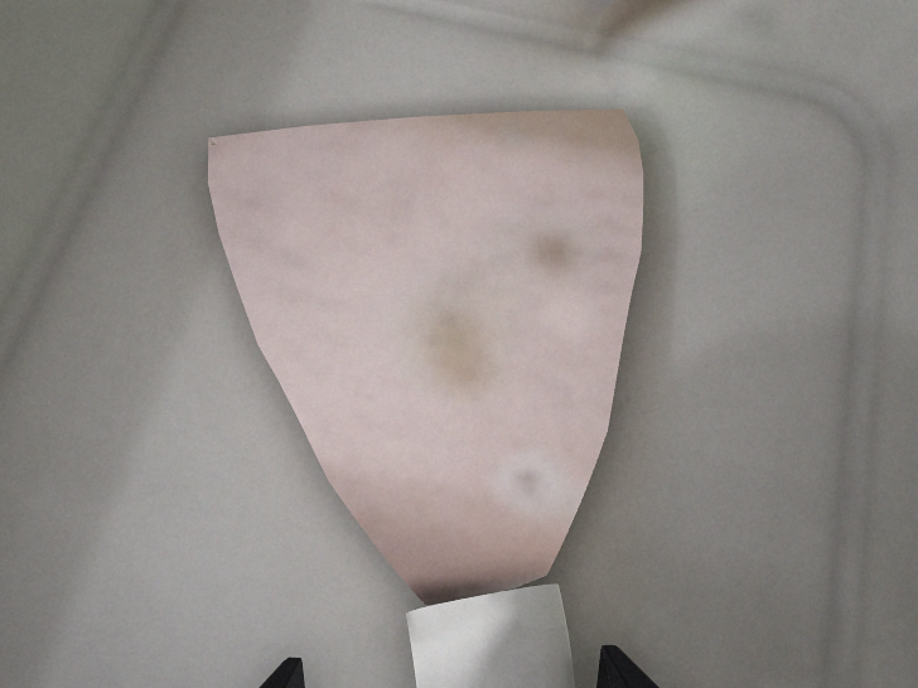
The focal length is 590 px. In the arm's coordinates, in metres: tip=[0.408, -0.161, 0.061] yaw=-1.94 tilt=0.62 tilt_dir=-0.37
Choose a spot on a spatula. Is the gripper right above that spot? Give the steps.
Spatula: at (458, 464)
Going straight down, the gripper lands at: (449, 658)
Offset right in the picture ≈ 0.001 m
Offset up in the picture ≈ 0.043 m
Picture right, in the arm's axes = (cos(yaw), sin(yaw)) = (cos(-1.94), sin(-1.94)) = (-0.361, -0.933)
Picture up, in the arm's axes = (-sin(yaw), cos(yaw)) = (0.933, -0.361)
Move = offset right × picture right + offset up × picture up = 0.001 × (-0.361, -0.933) + 0.043 × (0.933, -0.361) = (0.040, -0.016) m
Goal = tip + move = (0.408, -0.161) + (0.040, -0.016) = (0.448, -0.177) m
Length of the move = √(0.040² + (-0.016)²) = 0.043 m
Lined up (within 0.02 m)? 0.043 ≥ 0.02, so no
